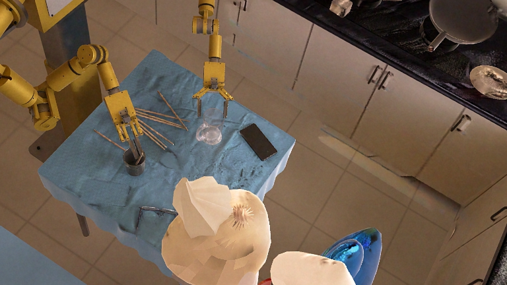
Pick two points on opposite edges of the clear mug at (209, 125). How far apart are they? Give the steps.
Real size ≈ 8.3 cm
Edges: (202, 123), (222, 129)
Size in pixels = sqrt((222 - 202)^2 + (129 - 123)^2) = 21 px
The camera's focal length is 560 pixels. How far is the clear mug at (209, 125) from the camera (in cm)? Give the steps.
Depth = focal length * real size / size in pixels = 560 * 8.3 / 21 = 221.3 cm
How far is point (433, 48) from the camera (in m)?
2.349
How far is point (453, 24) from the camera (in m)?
2.599
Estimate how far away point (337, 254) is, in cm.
210.5
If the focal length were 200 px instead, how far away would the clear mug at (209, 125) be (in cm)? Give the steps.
Depth = focal length * real size / size in pixels = 200 * 8.3 / 21 = 79.0 cm
